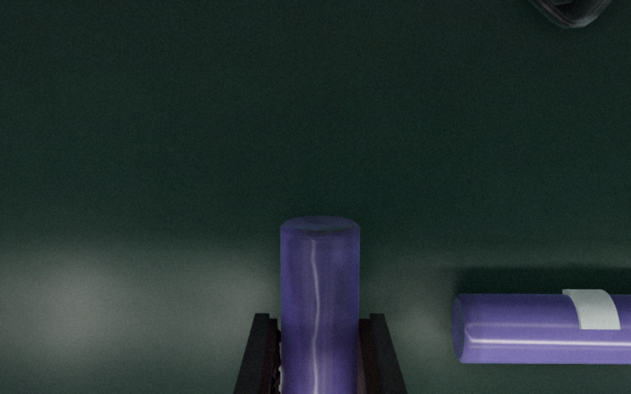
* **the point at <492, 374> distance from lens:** 18.6 centimetres
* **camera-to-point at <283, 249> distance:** 14.6 centimetres
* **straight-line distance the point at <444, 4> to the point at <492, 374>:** 10.3 centimetres
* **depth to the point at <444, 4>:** 16.5 centimetres
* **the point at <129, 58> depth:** 16.8 centimetres
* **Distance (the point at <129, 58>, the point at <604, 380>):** 15.9 centimetres
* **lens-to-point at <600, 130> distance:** 17.2 centimetres
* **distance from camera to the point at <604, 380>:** 18.7 centimetres
